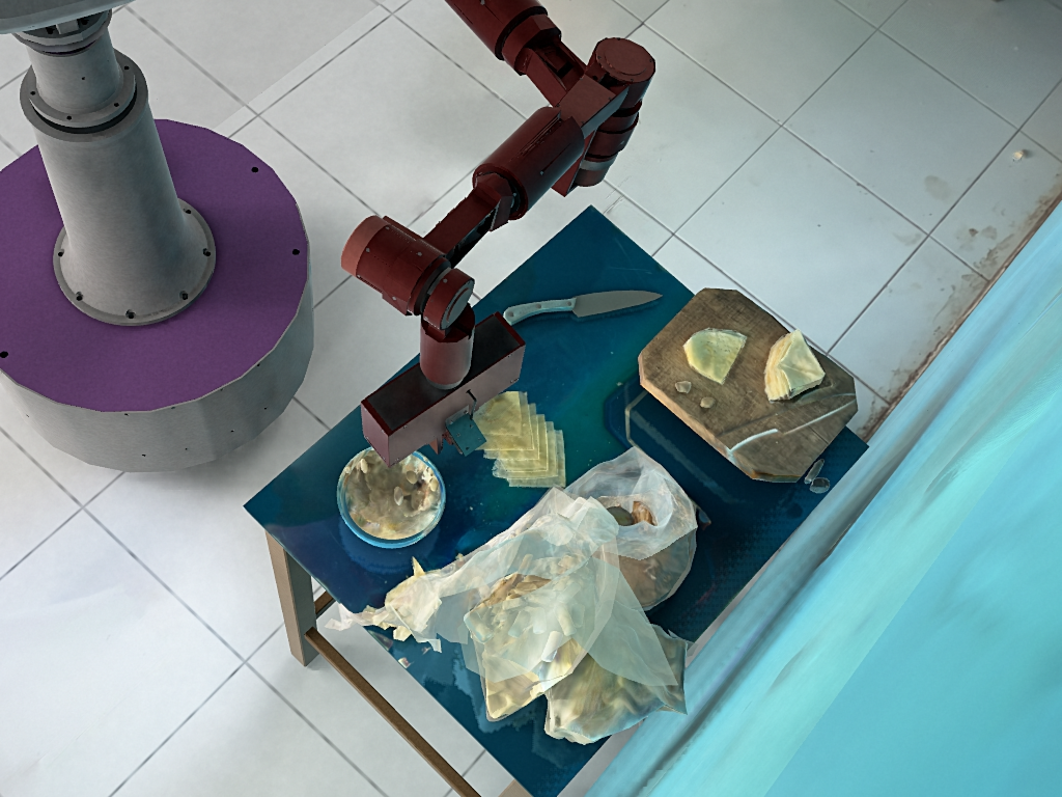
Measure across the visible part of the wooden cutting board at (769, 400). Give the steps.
True size ≈ 24.1 cm
Edges: (671, 319), (826, 447)
Apparent size = sqrt((826 - 671)^2 + (447 - 319)^2) = 201 px
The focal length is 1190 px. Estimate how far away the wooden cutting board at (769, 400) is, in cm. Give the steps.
Distance from the camera = focal length * true size / apparent size = 1190 * 24.1 / 201 = 142.7 cm
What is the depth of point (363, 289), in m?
2.343
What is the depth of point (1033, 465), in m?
0.719
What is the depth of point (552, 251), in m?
1.541
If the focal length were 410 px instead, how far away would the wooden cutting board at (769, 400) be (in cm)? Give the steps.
Distance from the camera = focal length * true size / apparent size = 410 * 24.1 / 201 = 49.2 cm
